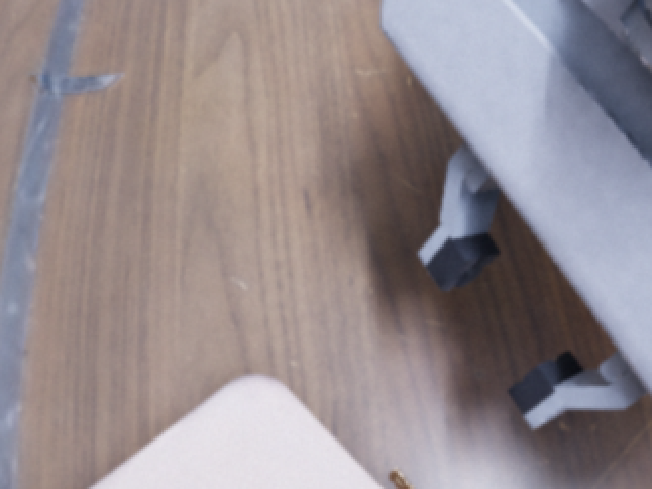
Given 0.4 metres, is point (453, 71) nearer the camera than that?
yes
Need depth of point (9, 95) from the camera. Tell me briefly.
0.360 metres, roughly.
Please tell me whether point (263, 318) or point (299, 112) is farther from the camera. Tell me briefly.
Looks like point (299, 112).
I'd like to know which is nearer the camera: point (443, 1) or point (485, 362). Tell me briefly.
Point (443, 1) is in front.
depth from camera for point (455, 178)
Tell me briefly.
I'd estimate 0.211 metres.
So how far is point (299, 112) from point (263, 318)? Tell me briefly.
Roughly 0.110 metres in a straight line.
